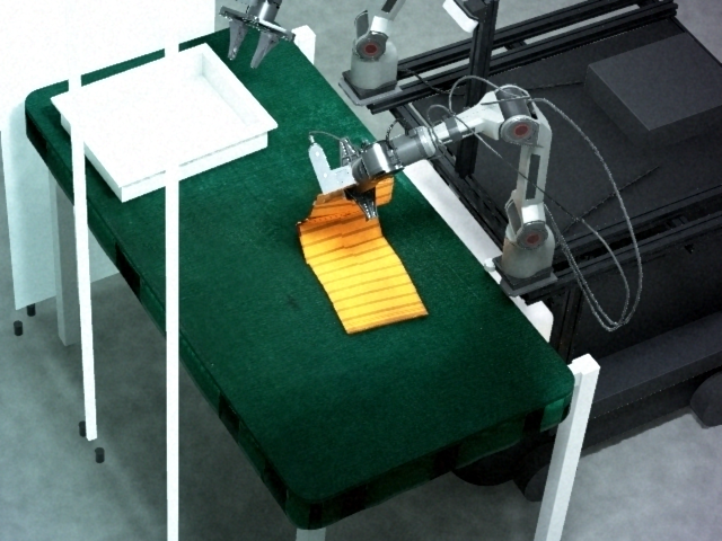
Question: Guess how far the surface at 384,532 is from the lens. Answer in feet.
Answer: 15 feet.

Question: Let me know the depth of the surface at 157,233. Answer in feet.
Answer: 13 feet.

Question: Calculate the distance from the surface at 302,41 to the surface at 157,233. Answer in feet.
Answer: 2 feet.

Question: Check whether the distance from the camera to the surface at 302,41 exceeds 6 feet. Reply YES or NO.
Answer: YES.

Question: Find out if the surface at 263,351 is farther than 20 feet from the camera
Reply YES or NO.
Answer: NO.

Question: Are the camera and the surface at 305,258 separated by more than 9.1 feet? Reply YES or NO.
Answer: YES.

